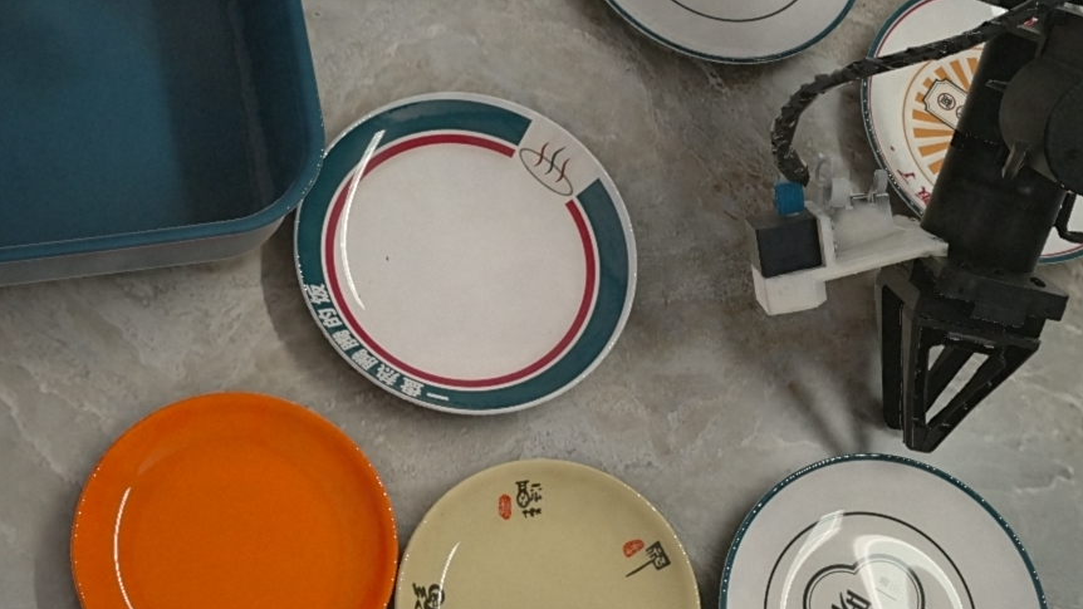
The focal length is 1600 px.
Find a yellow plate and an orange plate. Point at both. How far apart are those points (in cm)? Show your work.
Yellow plate: pixel (519, 559), depth ≈ 79.6 cm
Orange plate: pixel (167, 564), depth ≈ 76.1 cm
Offset in the image plane ≈ 16.8 cm
Depth offset = 79.6 - 76.1 = 3.5 cm
Distance = sqrt(offset in the image plane^2 + depth offset^2) = sqrt(16.8^2 + 3.5^2) = 17.2 cm
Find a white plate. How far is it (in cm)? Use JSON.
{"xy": [871, 599], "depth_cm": 82.5}
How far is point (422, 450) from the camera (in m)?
0.81
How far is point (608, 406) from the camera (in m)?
0.83
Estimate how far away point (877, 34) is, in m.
0.91
